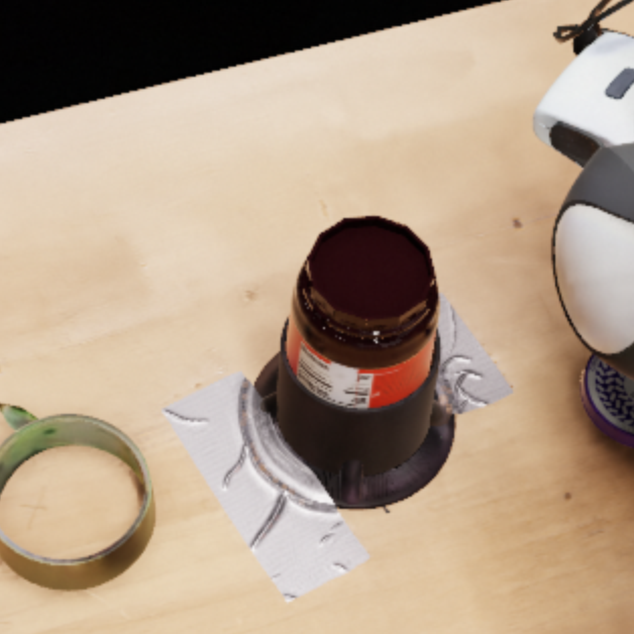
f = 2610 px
Relative to the camera, is pixel [412, 69] farther off than the bottle located at [358, 330]? Yes
Relative to the camera, is pixel [370, 13] farther off than pixel [322, 384]? Yes
Relative to the camera, is pixel [83, 572] farther off than pixel [433, 79]? No
What's the camera's distance to the tape roll located at [27, 435] (m)? About 1.29 m
